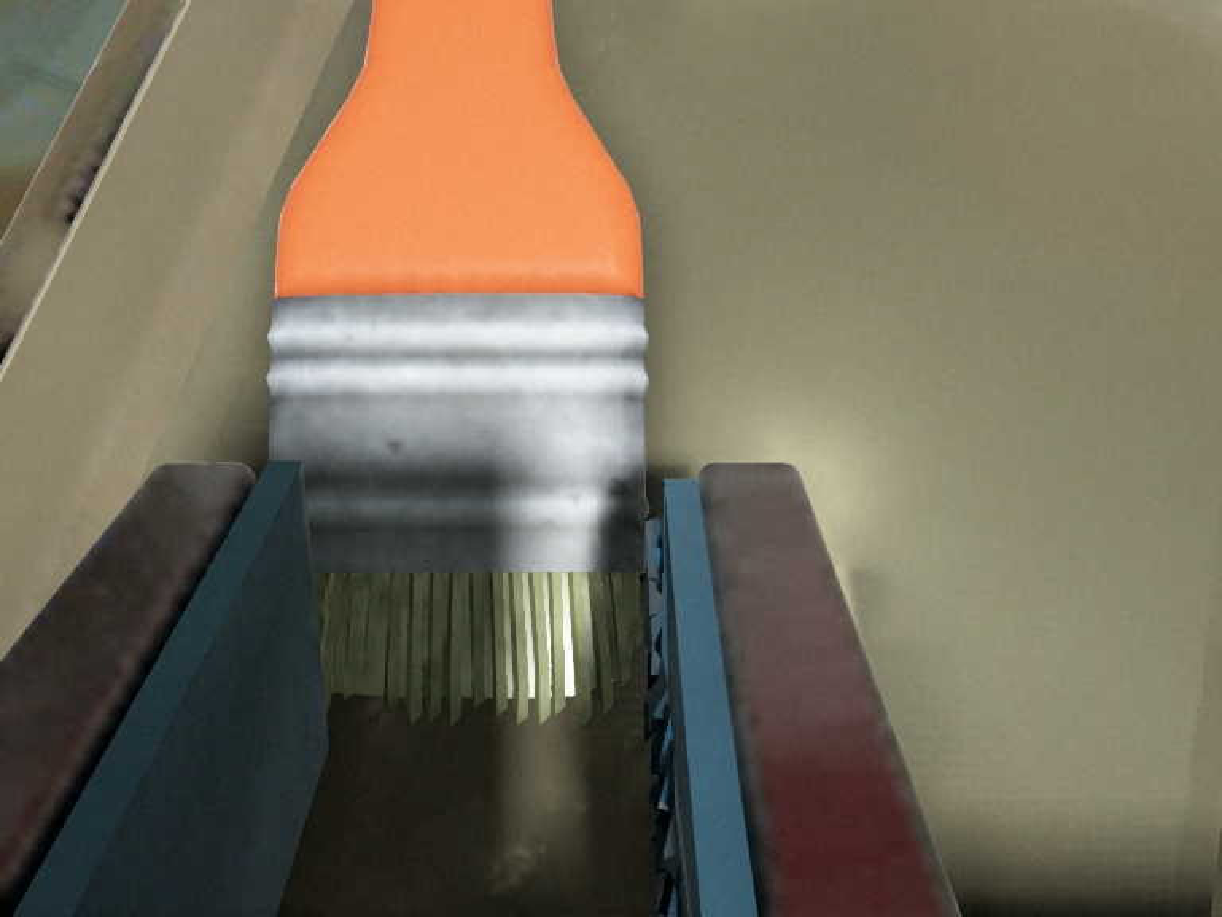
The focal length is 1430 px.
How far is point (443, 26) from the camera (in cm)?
13.5
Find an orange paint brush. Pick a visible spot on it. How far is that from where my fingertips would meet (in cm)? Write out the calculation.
Where the fingertips would meet: at (481, 608), depth: about 8.8 cm
Orange paint brush: at (451, 542), depth: about 12.8 cm
Forward = object depth - fingertip depth = 12.8 - 8.8 = 4.0 cm
Right of the fingertips: about -0.6 cm
Down from the fingertips: about -0.2 cm
Total distance = sqrt(forward^2 + right^2 + down^2) = sqrt(4.0^2 + (-0.6)^2 + (-0.2)^2) = 4.0 cm
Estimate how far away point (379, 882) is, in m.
0.120
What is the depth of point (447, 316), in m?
0.131
